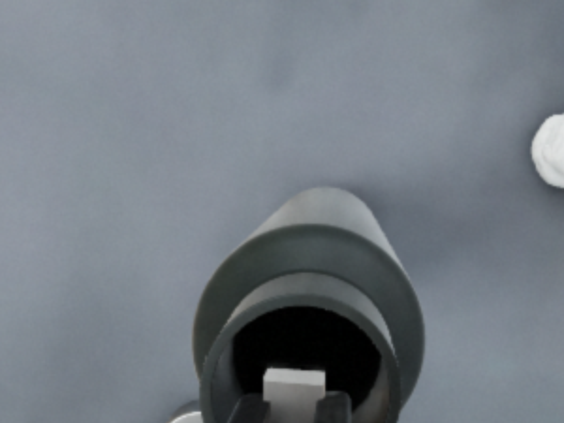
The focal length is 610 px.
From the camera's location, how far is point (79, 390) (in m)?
0.431

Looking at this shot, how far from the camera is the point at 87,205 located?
1.374 ft

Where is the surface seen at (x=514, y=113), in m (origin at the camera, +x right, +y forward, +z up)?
(0.154, 0.386, 0.065)

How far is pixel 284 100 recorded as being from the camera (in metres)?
0.399

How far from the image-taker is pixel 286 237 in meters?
0.182

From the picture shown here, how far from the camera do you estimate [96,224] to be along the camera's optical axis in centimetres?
41.9

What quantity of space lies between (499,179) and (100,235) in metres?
0.266

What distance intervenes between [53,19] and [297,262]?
12.19 inches

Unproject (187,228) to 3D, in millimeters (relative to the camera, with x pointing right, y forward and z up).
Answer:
(-60, 414, -10)

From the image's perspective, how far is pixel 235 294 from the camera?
0.582 feet

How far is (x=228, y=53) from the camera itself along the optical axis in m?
0.400

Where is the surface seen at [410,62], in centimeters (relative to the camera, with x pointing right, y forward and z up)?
(8.5, 38.8, 9.8)

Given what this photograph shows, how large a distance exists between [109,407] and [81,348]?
1.70 inches

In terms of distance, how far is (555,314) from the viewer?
0.396 metres

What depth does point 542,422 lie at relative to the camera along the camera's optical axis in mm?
404
